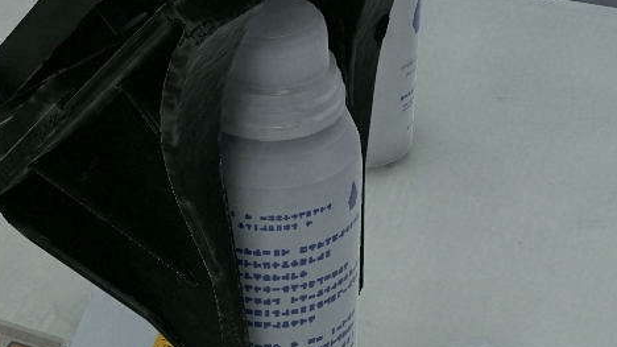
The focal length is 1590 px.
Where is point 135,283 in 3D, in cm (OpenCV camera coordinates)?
(-4.4, 2.7, 39.8)

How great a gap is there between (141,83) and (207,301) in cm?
6.4

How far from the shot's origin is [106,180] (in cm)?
38.0

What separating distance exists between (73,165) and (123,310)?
8.37 inches

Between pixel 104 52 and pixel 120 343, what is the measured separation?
0.22 meters

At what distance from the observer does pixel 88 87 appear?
1.125 ft

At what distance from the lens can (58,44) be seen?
361 millimetres

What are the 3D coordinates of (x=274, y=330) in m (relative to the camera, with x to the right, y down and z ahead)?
(-0.008, 0.039, 0.392)

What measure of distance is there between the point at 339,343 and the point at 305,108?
0.07 m

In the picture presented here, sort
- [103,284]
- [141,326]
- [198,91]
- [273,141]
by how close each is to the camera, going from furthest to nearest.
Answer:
[141,326]
[103,284]
[273,141]
[198,91]

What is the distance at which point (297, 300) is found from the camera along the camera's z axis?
38.8 cm

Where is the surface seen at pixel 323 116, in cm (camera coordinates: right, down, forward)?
(0.4, -1.3, 37.0)

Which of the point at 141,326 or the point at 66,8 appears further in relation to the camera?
the point at 141,326

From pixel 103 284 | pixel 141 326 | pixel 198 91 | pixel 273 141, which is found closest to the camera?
pixel 198 91

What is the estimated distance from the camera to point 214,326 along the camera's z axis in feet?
1.27

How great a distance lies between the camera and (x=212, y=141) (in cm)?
35.6

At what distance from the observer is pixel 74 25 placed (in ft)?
1.17

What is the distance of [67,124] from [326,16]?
7.5 centimetres

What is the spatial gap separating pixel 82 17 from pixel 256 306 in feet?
0.28

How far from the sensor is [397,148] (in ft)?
2.28

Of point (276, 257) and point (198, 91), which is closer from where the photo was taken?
point (198, 91)

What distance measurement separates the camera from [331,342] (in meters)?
0.40

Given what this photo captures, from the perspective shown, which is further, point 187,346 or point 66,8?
point 187,346
